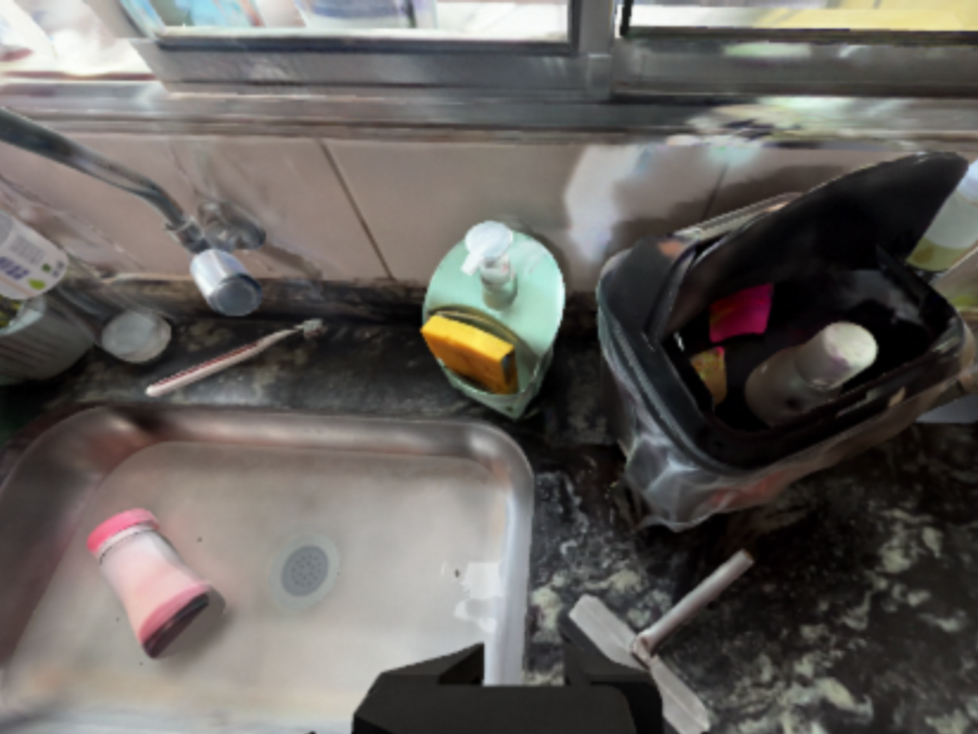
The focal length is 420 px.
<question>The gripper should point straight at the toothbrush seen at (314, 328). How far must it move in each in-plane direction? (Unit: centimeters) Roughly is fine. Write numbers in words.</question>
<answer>Left twenty-six centimetres; up twenty-one centimetres.</answer>
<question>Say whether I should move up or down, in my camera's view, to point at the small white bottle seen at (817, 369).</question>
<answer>Up.</answer>
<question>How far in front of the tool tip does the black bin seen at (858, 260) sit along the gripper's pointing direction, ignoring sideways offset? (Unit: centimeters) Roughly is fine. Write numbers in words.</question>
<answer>Seven centimetres.</answer>
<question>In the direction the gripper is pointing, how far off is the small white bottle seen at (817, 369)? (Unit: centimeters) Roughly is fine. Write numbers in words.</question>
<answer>Six centimetres.</answer>
